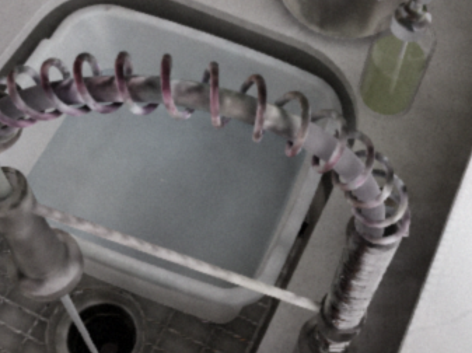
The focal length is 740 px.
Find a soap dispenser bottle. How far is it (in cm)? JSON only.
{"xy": [392, 58], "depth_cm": 73.7}
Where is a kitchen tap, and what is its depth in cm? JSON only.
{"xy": [41, 252], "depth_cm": 49.0}
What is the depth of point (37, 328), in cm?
93.0
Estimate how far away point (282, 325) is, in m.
0.705
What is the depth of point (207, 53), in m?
0.933
